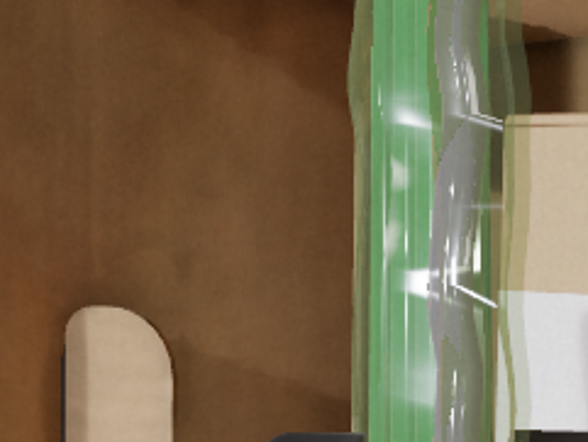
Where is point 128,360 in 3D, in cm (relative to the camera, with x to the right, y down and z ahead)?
(-4.0, 3.3, 28.6)

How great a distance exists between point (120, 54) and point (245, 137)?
0.05m

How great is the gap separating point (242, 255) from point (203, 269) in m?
0.02

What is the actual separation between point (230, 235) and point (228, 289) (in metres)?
0.02

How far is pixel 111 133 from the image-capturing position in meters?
0.31

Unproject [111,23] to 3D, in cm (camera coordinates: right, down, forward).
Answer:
(-4.6, -5.0, 30.7)

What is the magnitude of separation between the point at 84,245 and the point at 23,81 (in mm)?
42

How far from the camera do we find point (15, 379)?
0.915 ft

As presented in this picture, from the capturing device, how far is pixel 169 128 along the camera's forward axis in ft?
1.06

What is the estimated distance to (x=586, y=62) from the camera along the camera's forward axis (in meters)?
0.44

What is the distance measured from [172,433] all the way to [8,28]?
3.97 inches

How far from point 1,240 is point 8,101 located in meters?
0.03

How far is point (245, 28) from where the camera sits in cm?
35.1

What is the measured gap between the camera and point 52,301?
0.29 meters

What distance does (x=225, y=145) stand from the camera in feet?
1.13

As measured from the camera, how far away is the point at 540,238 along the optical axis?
355 mm

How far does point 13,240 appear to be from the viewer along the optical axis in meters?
0.28

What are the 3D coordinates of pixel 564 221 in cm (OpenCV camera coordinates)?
(8.1, 0.0, 35.1)
